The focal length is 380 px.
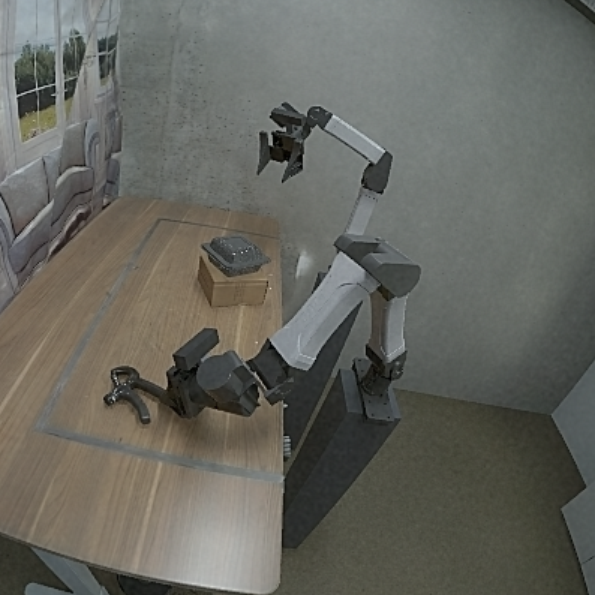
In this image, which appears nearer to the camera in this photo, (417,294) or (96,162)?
(96,162)

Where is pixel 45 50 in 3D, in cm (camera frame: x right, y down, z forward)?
(-57.9, -65.6, 65.4)

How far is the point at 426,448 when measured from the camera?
6.294ft

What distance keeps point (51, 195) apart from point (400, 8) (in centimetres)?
147.6

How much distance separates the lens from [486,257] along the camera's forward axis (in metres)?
1.818

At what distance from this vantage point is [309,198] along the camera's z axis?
1.645m

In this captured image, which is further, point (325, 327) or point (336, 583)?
point (336, 583)

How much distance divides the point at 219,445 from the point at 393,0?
1.680 m

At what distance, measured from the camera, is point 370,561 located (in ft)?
4.225

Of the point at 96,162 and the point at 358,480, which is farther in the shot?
the point at 358,480

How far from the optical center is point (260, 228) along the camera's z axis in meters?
1.542

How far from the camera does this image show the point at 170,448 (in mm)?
598

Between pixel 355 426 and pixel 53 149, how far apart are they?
42.55 inches

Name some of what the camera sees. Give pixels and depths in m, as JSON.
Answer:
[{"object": "brown cardboard box", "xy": [231, 293], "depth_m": 0.990}, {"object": "black grip trainer", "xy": [144, 414], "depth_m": 0.608}, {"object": "clamshell container", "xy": [245, 258], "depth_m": 0.955}]

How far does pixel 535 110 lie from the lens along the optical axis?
1.410 meters

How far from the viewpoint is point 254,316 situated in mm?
1003

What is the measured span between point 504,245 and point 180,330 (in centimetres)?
168.7

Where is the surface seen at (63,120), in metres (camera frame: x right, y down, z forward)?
(-0.626, -0.531, 0.843)
